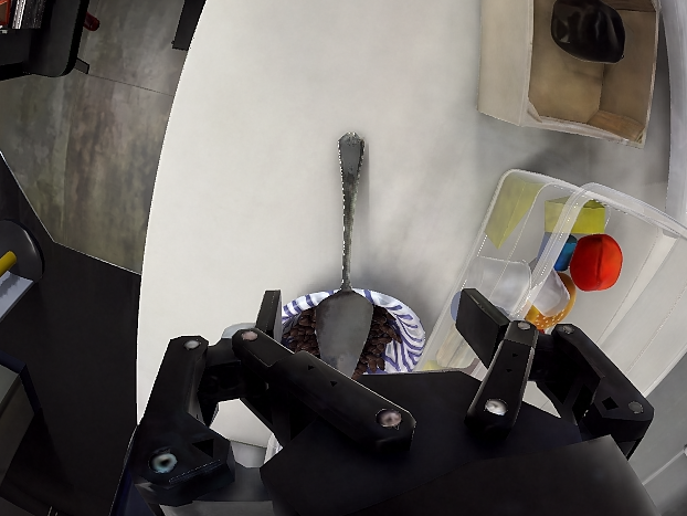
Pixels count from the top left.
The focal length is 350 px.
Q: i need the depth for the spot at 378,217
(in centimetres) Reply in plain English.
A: The depth of the spot at 378,217 is 28.5 cm.
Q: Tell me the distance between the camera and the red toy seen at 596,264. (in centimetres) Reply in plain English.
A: The photo places the red toy seen at 596,264 at a depth of 27.3 cm.
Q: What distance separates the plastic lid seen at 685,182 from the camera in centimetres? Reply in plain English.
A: The distance between the lens and the plastic lid seen at 685,182 is 20.2 cm.
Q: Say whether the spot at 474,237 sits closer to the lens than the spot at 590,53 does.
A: No
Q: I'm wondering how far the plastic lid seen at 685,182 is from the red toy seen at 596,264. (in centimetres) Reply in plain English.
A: The direct distance between the red toy seen at 596,264 and the plastic lid seen at 685,182 works out to 11.8 cm.
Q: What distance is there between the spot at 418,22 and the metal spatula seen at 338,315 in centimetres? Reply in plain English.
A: The distance separating the spot at 418,22 and the metal spatula seen at 338,315 is roughly 23.0 cm.
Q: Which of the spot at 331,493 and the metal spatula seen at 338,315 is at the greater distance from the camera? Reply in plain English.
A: Between the spot at 331,493 and the metal spatula seen at 338,315, the greater distance from the camera belongs to the metal spatula seen at 338,315.
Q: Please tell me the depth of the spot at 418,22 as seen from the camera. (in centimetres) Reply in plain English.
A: The camera is separated from the spot at 418,22 by 20.7 cm.
